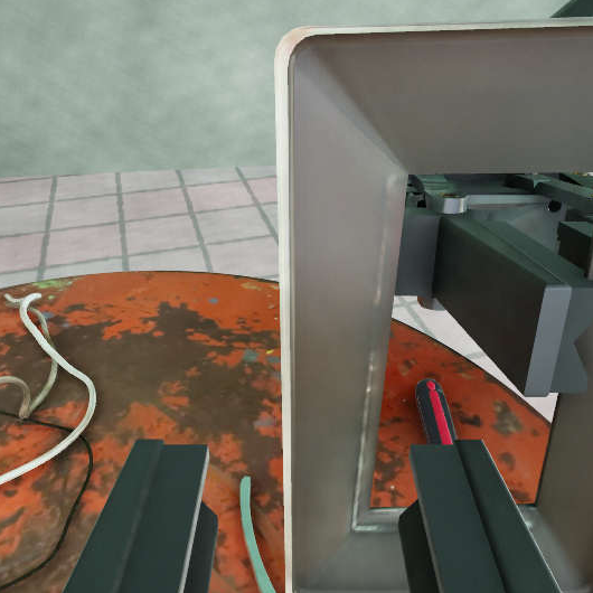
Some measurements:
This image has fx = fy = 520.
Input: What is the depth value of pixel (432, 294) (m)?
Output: About 0.15m from the camera.
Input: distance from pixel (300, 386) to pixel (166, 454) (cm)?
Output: Close to 3cm.
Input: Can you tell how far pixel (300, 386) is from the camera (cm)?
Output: The depth is 10cm.
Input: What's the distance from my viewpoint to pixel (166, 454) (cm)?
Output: Roughly 8cm.
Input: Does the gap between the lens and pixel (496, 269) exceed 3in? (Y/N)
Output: Y
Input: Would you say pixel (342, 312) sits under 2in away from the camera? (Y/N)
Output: N
